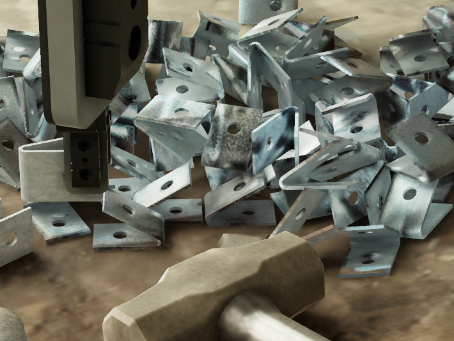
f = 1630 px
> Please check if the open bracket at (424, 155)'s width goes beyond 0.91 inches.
Yep
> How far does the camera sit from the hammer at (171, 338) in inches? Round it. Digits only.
32
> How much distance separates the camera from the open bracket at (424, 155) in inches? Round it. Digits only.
37
